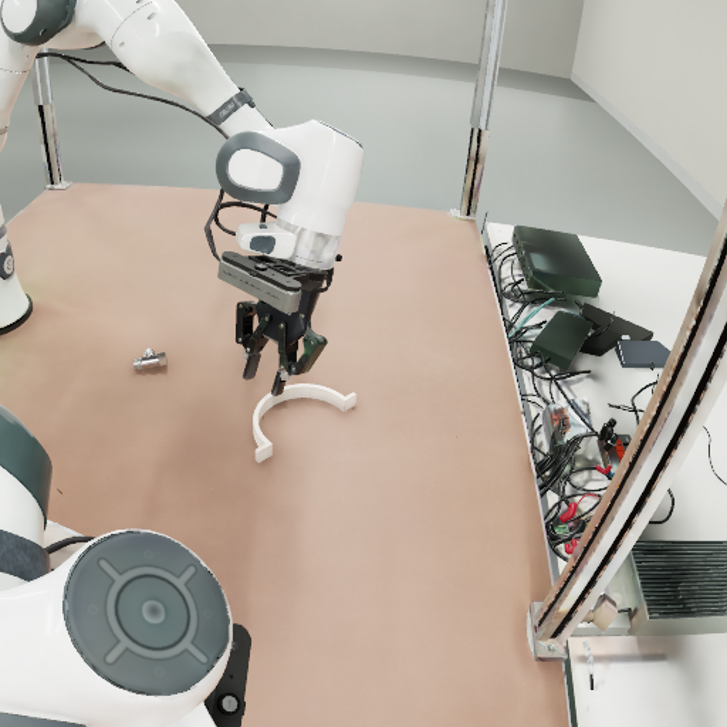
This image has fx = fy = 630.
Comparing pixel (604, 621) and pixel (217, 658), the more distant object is pixel (604, 621).
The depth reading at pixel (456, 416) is 41 inches.
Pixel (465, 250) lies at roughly 58 inches from the camera.
